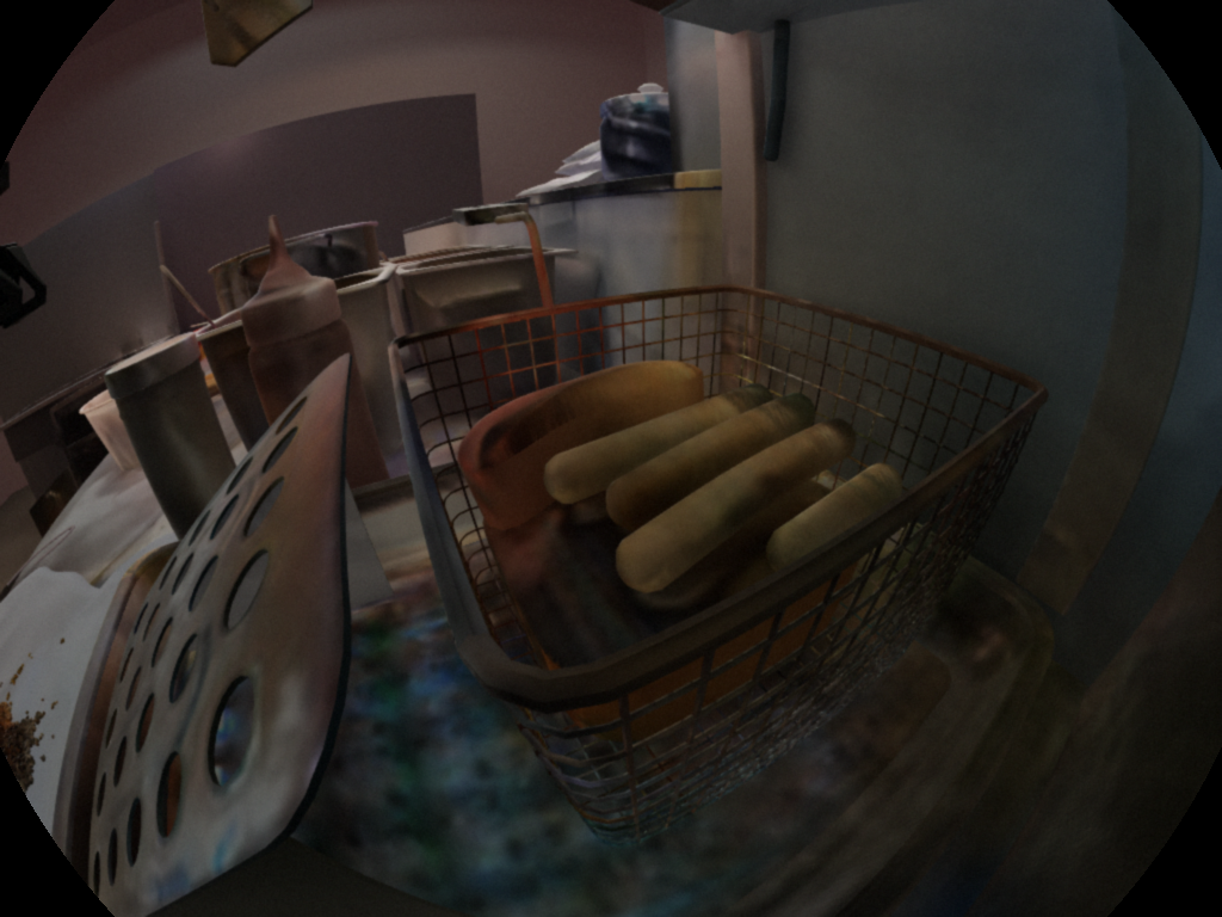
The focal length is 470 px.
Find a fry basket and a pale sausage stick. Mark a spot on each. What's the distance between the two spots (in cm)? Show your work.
Fry basket: pixel (714, 631), depth ≈ 4.5 cm
Pale sausage stick: pixel (653, 551), depth ≈ 12.1 cm
Difference in the image plane ≈ 0.7 cm
Depth difference = 12.1 − 4.5 = 7.6 cm
Total distance = √(difference in the image plane² + depth difference²) = √(0.7² + 7.6²) = 7.6 cm
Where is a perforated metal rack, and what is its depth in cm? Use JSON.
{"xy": [279, 541], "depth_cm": 7.0}
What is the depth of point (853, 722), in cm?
14.1
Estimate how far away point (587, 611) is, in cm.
12.7
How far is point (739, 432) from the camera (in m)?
0.17
